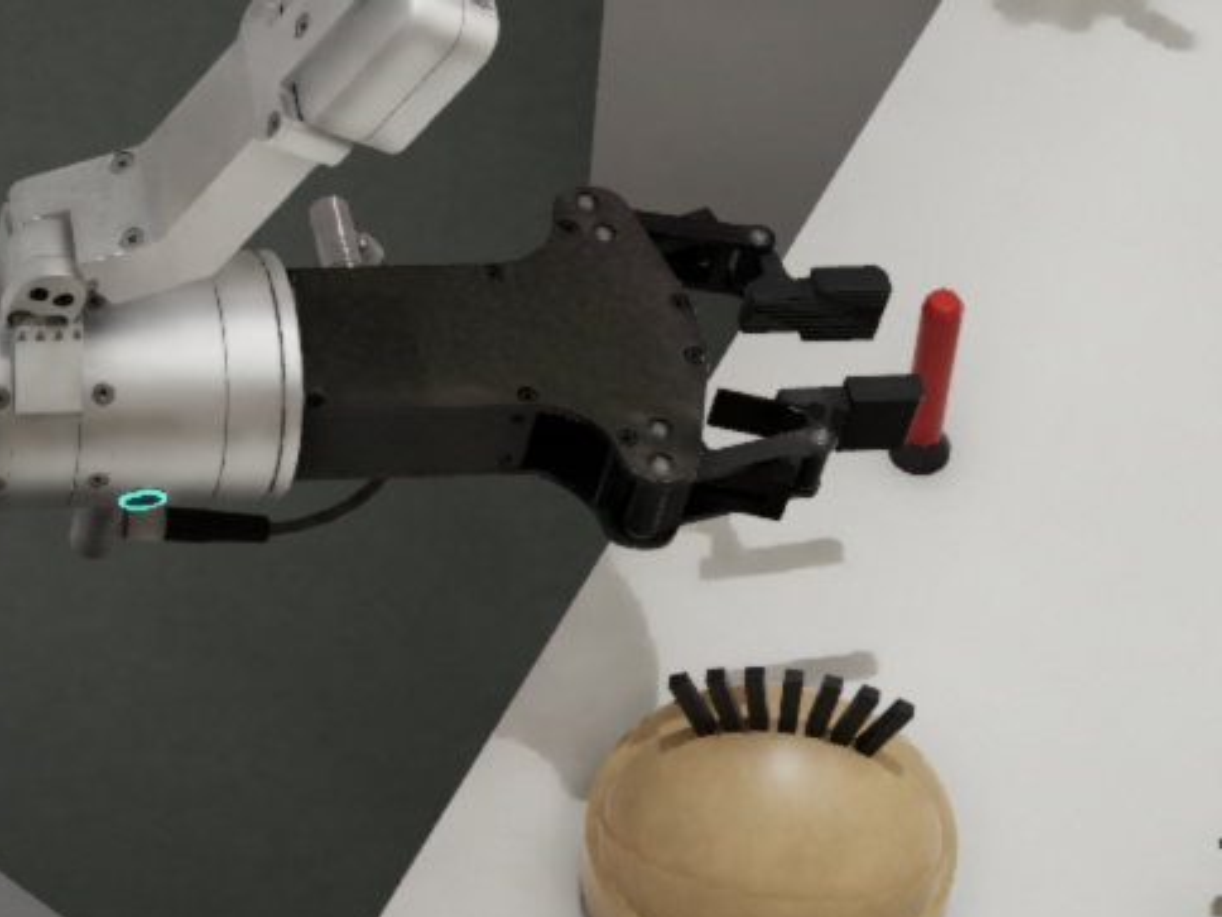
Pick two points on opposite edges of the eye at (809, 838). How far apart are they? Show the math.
True span ≈ 8.8 cm
Endpoints: (583, 838), (956, 838)
Apparent span = 956 - 583 = 373 px
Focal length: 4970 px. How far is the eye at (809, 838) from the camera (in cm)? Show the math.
Depth = focal length · true span / apparent span = 4970 · 8.8 / 373 = 117.3 cm
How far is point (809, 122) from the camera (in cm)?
221.6
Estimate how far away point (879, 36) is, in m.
2.15
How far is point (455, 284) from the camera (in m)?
1.15
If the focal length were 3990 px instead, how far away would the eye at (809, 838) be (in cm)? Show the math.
Depth = focal length · true span / apparent span = 3990 · 8.8 / 373 = 94.1 cm
